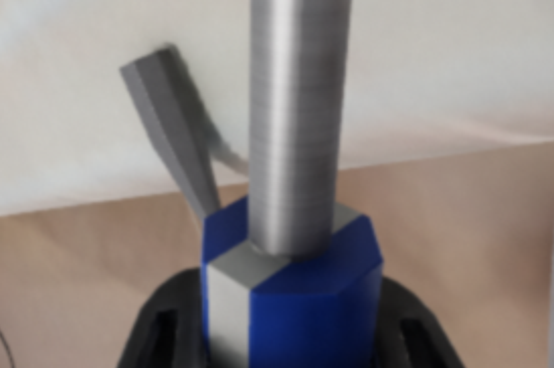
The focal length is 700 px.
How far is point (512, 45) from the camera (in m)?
0.168
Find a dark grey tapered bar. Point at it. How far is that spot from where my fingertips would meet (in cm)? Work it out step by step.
Where the fingertips would meet: pixel (281, 308), depth ≈ 9.3 cm
Dark grey tapered bar: pixel (185, 150), depth ≈ 25.0 cm
Forward = object depth - fingertip depth = 25.0 - 9.3 = 15.7 cm
Right of the fingertips ≈ -2.2 cm
Down from the fingertips ≈ -2.8 cm
Straight-line distance = √(forward² + right² + down²) = √(15.7² + (-2.2)² + (-2.8)²) = 16.1 cm
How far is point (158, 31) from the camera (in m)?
0.253
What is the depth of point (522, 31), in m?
0.165
